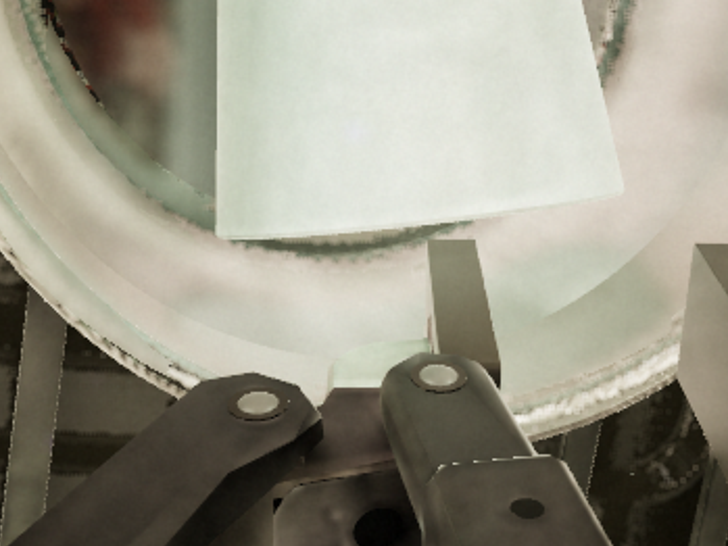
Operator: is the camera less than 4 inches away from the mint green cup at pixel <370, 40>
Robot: No
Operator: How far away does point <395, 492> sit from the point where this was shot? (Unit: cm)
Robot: Approximately 12.1 centimeters
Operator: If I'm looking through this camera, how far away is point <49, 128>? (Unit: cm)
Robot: Approximately 27.0 centimeters
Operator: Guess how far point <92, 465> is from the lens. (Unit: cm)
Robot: Approximately 34.6 centimeters
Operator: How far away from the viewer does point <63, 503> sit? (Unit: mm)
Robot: Approximately 103 millimeters
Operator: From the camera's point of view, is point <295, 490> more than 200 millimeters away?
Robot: No
